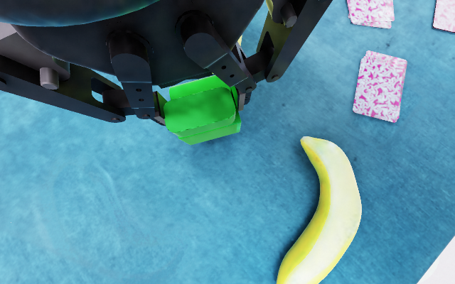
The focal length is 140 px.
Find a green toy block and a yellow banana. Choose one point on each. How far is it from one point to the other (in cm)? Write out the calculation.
Green toy block: pixel (199, 102), depth ~ 11.9 cm
Yellow banana: pixel (322, 246), depth ~ 13.9 cm
Gap in the image plane ~ 17.8 cm
Depth gap = 13.9 - 11.9 = 2.0 cm
Distance = sqrt(gap in the image plane**2 + depth gap**2) = sqrt(17.8**2 + 2.0**2) = 17.9 cm
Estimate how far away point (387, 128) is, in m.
0.192
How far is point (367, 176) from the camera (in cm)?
18.2
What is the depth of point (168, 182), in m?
0.190
